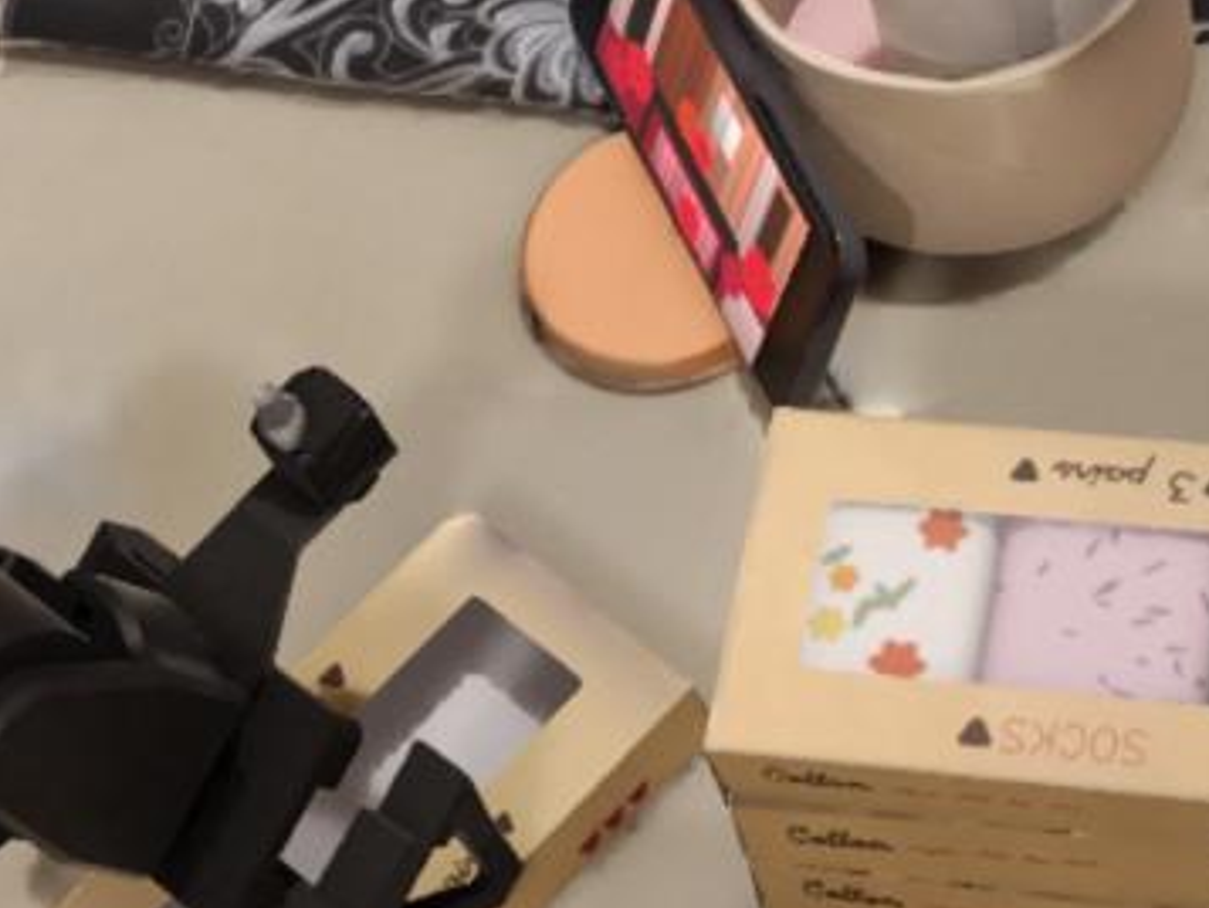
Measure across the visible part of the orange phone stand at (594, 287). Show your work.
Real size: about 5.1 cm
Opposite edges: (536, 318), (683, 241)
Size in the image = sqrt((683 - 536)^2 + (318 - 241)^2) = 166 px
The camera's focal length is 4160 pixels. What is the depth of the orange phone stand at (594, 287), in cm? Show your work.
Depth = focal length * real size / size in the image = 4160 * 5.1 / 166 = 127.8 cm
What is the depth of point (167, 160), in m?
1.348
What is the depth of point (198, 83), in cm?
136.1
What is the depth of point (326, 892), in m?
1.088
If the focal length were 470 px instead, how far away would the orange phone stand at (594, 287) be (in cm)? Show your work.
Depth = focal length * real size / size in the image = 470 * 5.1 / 166 = 14.4 cm
